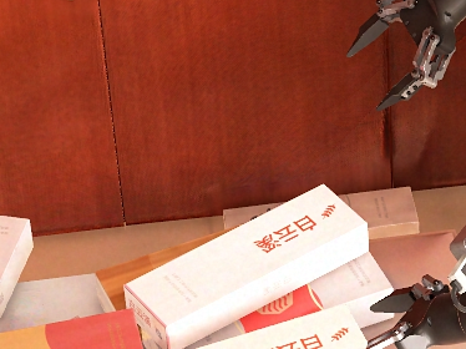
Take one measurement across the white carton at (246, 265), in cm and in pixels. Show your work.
Actual size: about 10.0 cm
Endpoints: (229, 231), (266, 305)
Size in the image = sqrt((266 - 229)^2 + (305 - 231)^2) = 83 px
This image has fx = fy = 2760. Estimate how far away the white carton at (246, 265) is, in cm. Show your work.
Distance = focal length * actual size / size in the image = 2760 * 10.0 / 83 = 332.5 cm
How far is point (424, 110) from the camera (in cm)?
399.1
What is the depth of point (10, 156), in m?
3.93
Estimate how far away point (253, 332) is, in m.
3.11
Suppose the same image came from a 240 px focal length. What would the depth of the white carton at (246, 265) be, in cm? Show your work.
Distance = focal length * actual size / size in the image = 240 * 10.0 / 83 = 28.9 cm
